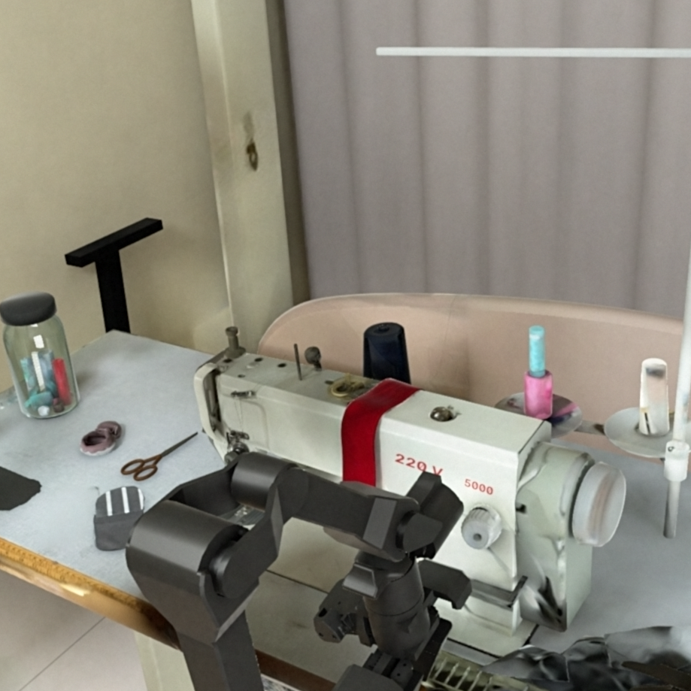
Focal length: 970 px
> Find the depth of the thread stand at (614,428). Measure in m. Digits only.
1.26
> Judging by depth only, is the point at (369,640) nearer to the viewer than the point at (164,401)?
Yes.
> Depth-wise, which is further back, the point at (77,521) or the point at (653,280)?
point at (653,280)
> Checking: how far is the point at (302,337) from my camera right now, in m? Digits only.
1.93
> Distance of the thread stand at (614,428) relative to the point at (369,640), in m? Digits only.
0.49
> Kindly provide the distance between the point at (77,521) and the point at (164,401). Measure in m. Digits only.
0.34
